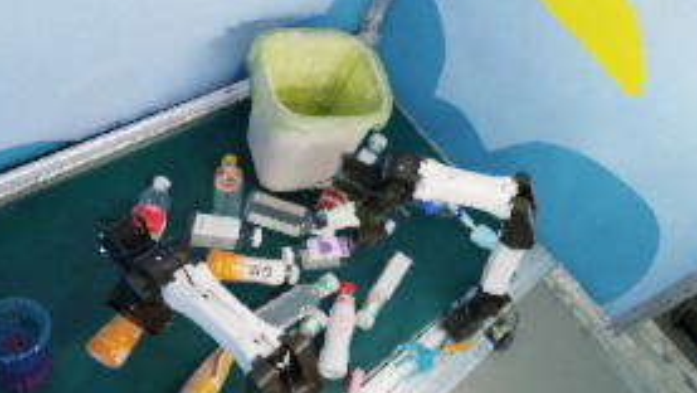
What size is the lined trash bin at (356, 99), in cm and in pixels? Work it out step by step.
Real span ≈ 29.2 cm
Edges: (247, 80), (387, 80)
Apparent span = 387 - 247 = 140 px
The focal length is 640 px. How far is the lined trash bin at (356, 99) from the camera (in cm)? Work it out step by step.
Distance from the camera = focal length × real span / apparent span = 640 × 29.2 / 140 = 133.5 cm
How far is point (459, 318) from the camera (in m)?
1.48
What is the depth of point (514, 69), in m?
1.52
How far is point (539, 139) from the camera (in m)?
1.56
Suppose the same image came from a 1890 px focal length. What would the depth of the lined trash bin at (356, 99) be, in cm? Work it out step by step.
Distance from the camera = focal length × real span / apparent span = 1890 × 29.2 / 140 = 394.2 cm
